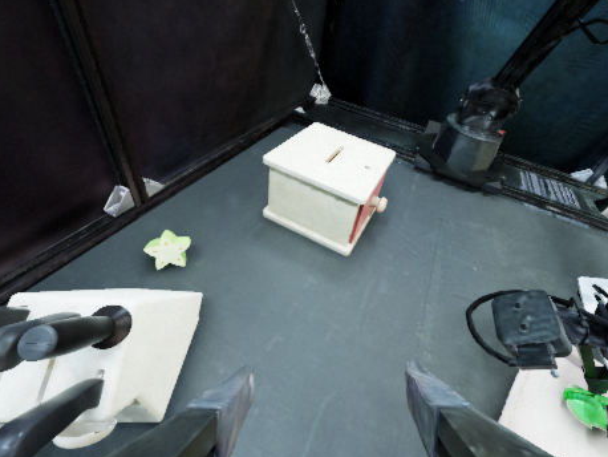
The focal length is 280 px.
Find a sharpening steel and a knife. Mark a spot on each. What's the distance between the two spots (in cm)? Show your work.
Sharpening steel: pixel (39, 344), depth ~ 11.8 cm
Knife: pixel (37, 427), depth ~ 11.6 cm
Gap in the image plane ~ 3.3 cm
Depth gap = 11.8 - 11.6 = 0.2 cm
Distance = sqrt(gap in the image plane**2 + depth gap**2) = sqrt(3.3**2 + 0.2**2) = 3.3 cm
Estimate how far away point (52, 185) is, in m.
0.304
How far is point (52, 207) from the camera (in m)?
0.312
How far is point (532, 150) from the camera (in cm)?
75.6
